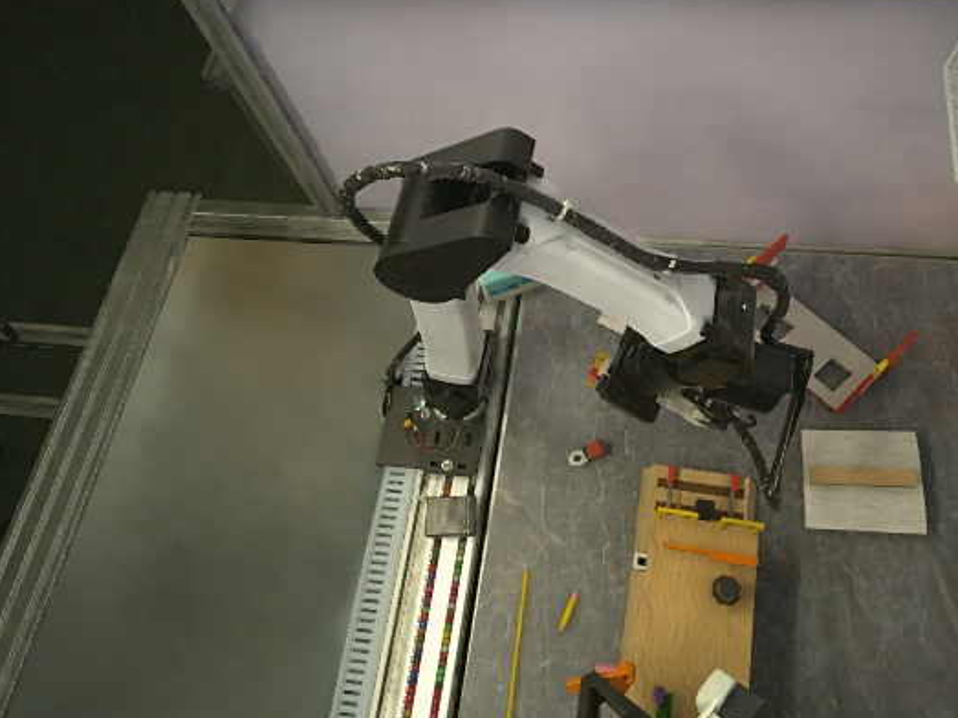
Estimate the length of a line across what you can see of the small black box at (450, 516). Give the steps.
True size ≈ 6.3 cm
Endpoints: (425, 516), (477, 516)
Apparent size = 477 − 425 = 52 px
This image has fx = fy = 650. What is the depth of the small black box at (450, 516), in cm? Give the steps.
Depth = focal length × true size ÷ apparent size = 650 × 6.3 ÷ 52 = 78.8 cm
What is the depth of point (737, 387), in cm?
60.8
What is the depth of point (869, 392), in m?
0.818
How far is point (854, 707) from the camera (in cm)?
68.6
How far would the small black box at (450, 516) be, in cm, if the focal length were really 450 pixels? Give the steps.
Depth = focal length × true size ÷ apparent size = 450 × 6.3 ÷ 52 = 54.5 cm
